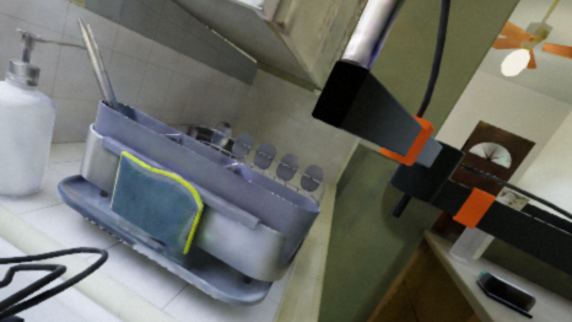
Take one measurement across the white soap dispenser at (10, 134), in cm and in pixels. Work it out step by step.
True span: about 14.2 cm
Edges: (0, 196), (19, 83)
Span in the image = sqrt((19 - 0)^2 + (196 - 83)^2) = 115 px
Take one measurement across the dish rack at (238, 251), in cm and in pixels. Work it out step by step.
True span: about 29.3 cm
Edges: (86, 141), (299, 248)
Span in the image = sqrt((299 - 86)^2 + (248 - 141)^2) = 238 px
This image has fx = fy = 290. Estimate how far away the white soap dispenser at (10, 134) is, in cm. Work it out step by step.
Depth = focal length * true span / span in the image = 290 * 14.2 / 115 = 35.8 cm
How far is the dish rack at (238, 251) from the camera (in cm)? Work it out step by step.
Depth = focal length * true span / span in the image = 290 * 29.3 / 238 = 35.7 cm
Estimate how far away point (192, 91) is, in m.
0.923
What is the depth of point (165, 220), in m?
0.340
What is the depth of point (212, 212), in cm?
32.9
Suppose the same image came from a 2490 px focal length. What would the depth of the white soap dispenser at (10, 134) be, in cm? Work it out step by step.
Depth = focal length * true span / span in the image = 2490 * 14.2 / 115 = 307.5 cm
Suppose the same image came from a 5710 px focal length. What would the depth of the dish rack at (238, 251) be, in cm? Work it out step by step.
Depth = focal length * true span / span in the image = 5710 * 29.3 / 238 = 703.0 cm
